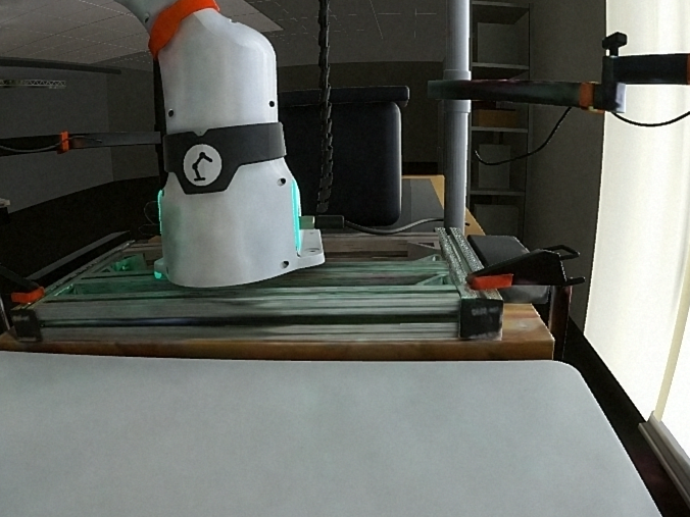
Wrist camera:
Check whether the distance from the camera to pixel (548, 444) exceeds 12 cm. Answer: Yes.
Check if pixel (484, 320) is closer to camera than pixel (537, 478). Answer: No.
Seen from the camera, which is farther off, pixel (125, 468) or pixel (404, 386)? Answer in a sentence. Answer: Pixel (404, 386) is deeper.
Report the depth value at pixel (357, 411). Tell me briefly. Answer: Approximately 32.2 cm.
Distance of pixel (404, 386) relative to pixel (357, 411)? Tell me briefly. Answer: Around 4.6 cm, point to point.
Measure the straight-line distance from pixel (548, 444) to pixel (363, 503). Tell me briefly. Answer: Best guess: 12.3 cm.
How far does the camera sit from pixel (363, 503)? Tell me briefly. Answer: Around 23.4 cm.
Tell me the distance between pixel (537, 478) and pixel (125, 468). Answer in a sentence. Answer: That's roughly 25.1 cm.
